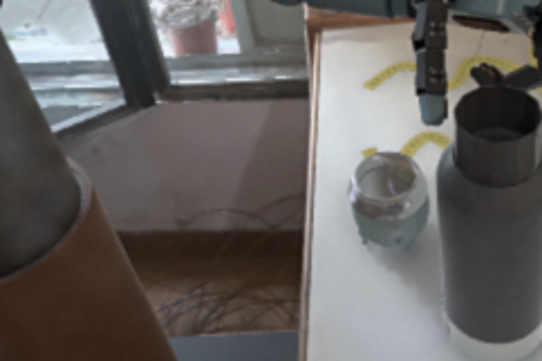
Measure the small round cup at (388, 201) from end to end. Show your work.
Actual span ≈ 9.3 cm
Endpoints: (388, 152), (388, 246)
Apparent span = 246 − 152 = 94 px
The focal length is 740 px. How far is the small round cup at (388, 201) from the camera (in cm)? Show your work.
Depth = focal length × actual span ÷ apparent span = 740 × 9.3 ÷ 94 = 73.2 cm
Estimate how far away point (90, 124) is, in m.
1.321
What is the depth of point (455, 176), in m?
0.544
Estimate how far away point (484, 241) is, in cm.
54.6
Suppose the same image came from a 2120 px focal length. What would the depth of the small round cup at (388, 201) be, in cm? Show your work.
Depth = focal length × actual span ÷ apparent span = 2120 × 9.3 ÷ 94 = 209.7 cm
